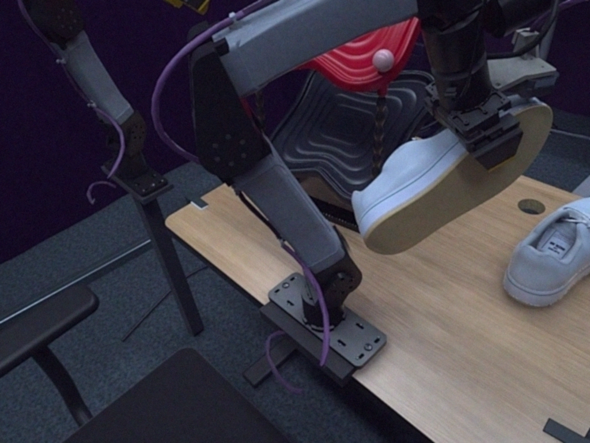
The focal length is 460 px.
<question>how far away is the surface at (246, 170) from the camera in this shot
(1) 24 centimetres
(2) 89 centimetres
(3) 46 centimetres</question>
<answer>(3)</answer>
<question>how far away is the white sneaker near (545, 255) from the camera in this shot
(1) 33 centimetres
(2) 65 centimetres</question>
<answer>(2)</answer>
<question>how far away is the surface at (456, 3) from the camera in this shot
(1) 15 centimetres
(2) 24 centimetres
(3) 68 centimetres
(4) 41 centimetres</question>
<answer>(4)</answer>
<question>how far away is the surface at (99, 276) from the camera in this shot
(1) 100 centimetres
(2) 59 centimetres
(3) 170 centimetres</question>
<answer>(3)</answer>
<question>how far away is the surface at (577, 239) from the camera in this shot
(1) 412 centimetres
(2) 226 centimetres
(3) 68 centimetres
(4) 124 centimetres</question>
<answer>(3)</answer>
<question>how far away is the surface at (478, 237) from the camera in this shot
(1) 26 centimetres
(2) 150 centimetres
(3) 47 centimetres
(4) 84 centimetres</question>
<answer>(4)</answer>
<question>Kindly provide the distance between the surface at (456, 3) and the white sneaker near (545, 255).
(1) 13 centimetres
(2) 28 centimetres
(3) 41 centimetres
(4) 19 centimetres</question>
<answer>(3)</answer>
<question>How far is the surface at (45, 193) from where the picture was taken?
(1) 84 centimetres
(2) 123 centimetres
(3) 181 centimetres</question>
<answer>(3)</answer>
